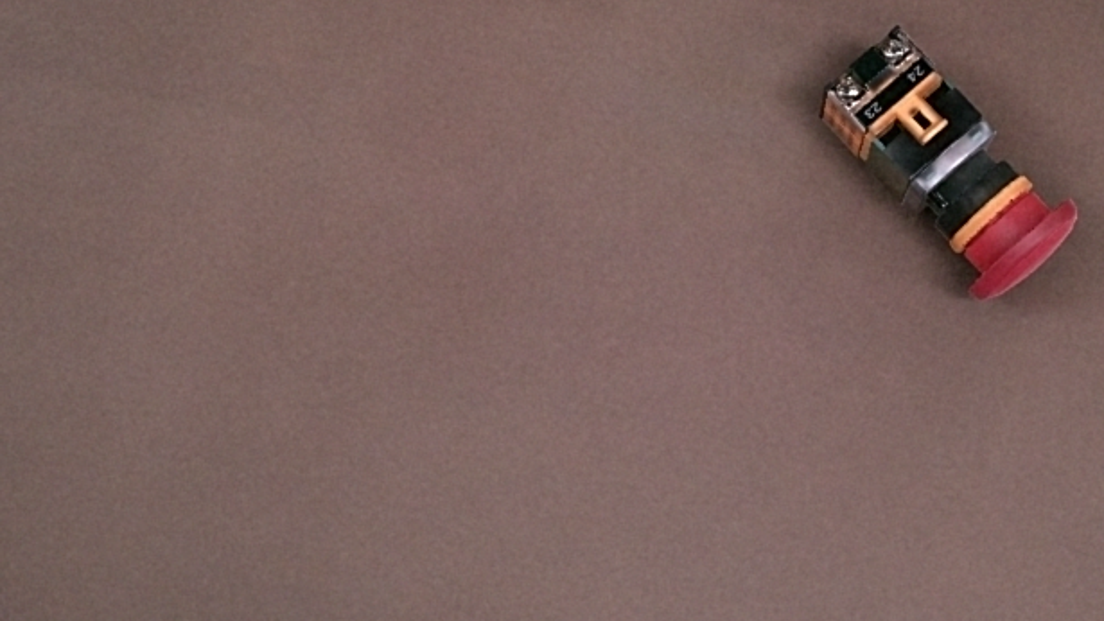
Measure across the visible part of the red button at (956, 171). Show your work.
Physical size: about 7.6 cm
Opposite edges: (859, 57), (1037, 265)
Size in pixels = sqrt((1037 - 859)^2 + (265 - 57)^2) = 274 px
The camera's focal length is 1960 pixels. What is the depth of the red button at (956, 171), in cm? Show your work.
Distance from the camera = focal length * physical size / size in pixels = 1960 * 7.6 / 274 = 54.4 cm
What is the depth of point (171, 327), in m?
0.572
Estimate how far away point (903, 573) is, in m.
0.552
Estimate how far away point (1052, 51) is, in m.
0.591
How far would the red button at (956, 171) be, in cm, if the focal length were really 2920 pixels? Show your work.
Distance from the camera = focal length * physical size / size in pixels = 2920 * 7.6 / 274 = 81.0 cm
